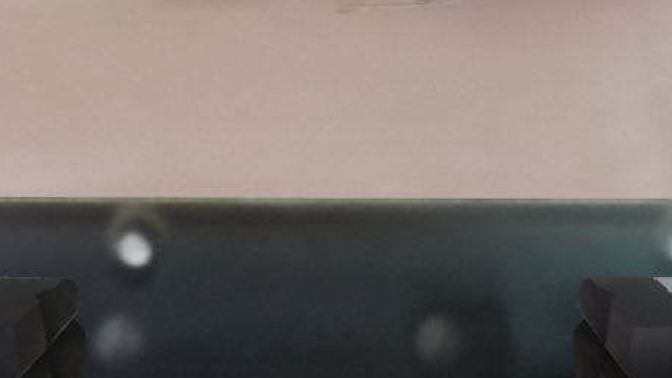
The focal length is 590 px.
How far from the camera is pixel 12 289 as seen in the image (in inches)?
3.33

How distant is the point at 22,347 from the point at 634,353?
79 millimetres

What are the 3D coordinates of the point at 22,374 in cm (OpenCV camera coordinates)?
(-4.2, 2.5, 8.0)

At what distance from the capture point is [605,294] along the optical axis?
82 mm

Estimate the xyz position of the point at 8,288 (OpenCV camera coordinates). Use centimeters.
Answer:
(-4.7, 1.4, 8.5)

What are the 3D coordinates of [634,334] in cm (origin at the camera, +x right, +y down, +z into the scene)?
(3.8, 1.8, 7.3)

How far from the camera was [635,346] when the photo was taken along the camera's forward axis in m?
0.07

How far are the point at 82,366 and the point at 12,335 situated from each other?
2.1 centimetres

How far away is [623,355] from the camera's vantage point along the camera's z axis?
75mm

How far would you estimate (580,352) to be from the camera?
3.53 inches

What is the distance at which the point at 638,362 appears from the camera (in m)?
0.07

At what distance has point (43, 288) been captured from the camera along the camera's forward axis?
0.09m

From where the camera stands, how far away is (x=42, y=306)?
0.08 metres

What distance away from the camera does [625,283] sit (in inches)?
3.30
